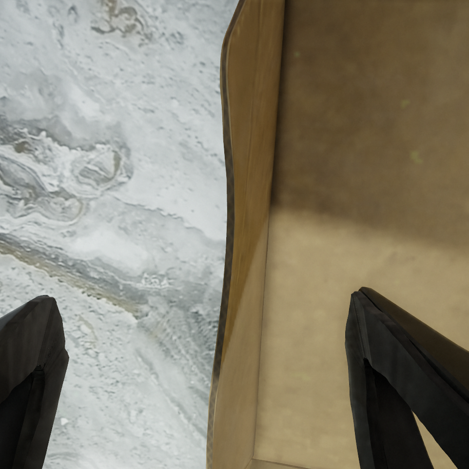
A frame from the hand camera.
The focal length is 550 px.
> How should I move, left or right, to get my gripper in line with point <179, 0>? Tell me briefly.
With respect to the fingers, point <179, 0> is located on the left.
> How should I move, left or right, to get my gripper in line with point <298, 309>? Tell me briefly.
With respect to the fingers, point <298, 309> is located on the right.
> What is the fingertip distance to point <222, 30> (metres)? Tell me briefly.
The separation between the fingertips and point <222, 30> measures 0.154 metres.
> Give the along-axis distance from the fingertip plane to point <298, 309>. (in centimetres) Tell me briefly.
Along where the gripper points, the separation between its tips and point <298, 309> is 3.6 centimetres.
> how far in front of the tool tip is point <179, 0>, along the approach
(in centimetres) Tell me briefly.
In the gripper's forward direction, the gap from the tips to point <179, 0> measures 16.0 centimetres.
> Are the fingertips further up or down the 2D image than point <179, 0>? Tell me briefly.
The fingertips are further down in the 2D image.
